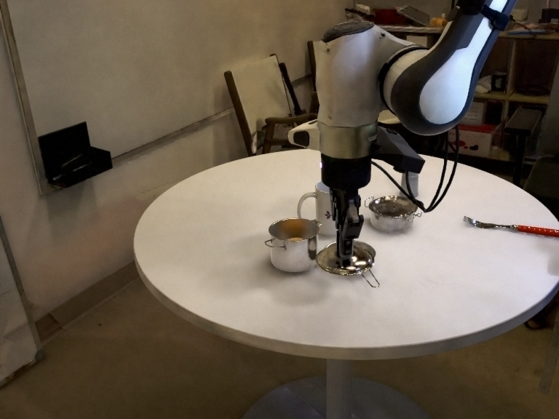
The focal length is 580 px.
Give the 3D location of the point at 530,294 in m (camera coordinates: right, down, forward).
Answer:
(0.428, 0.146, 0.981)

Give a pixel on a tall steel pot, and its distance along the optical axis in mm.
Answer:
(302, 261), 1059 mm

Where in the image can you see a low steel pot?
(389, 221)

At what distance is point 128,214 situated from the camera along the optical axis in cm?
232.6

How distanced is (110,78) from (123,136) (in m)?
0.23

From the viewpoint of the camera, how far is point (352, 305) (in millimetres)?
970

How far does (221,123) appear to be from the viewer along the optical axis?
9.024ft

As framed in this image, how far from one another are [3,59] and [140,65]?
0.57 meters

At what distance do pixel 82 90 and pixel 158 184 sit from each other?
56.9 cm

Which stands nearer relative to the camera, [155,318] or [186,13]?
[155,318]

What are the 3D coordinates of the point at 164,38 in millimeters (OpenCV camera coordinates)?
(-458, -681, 2290)

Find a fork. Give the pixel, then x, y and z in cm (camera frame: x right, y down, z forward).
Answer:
[485,226], at (43.2, 3.6, 120.9)

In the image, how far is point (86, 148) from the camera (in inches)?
80.46

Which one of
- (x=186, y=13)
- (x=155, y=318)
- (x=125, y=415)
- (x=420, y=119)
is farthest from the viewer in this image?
(x=186, y=13)

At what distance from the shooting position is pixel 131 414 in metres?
1.75

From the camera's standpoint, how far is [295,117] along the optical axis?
2.49 metres

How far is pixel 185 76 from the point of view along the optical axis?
244.8cm

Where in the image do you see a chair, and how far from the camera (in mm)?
(260, 104), 2822 mm

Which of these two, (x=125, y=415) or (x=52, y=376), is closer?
(x=125, y=415)

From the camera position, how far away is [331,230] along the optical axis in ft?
3.90

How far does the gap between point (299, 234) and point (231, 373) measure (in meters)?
0.94
